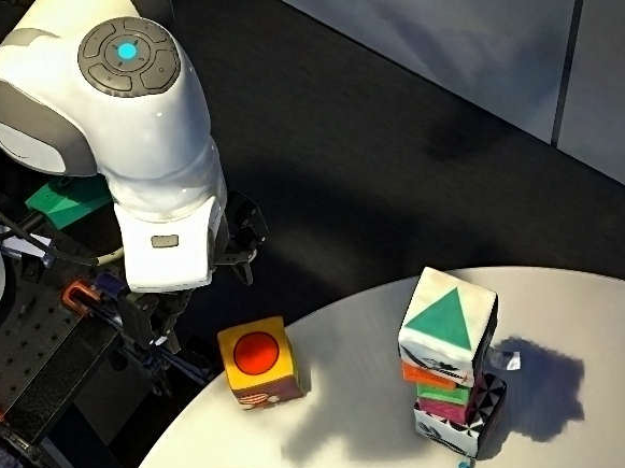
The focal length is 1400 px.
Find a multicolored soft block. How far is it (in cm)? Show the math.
Pixel: (271, 365)
Edges: (249, 322), (270, 404)
Size in pixels = √((270 - 249)² + (404 - 322)²) = 85 px
Real size ≈ 10.1 cm
Depth = focal length × real size / size in pixels = 1400 × 10.1 / 85 = 166.4 cm
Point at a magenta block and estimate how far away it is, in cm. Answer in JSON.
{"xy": [457, 414], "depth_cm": 152.3}
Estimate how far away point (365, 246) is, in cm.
253.8
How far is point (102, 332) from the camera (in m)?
1.66
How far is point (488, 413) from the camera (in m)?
1.54
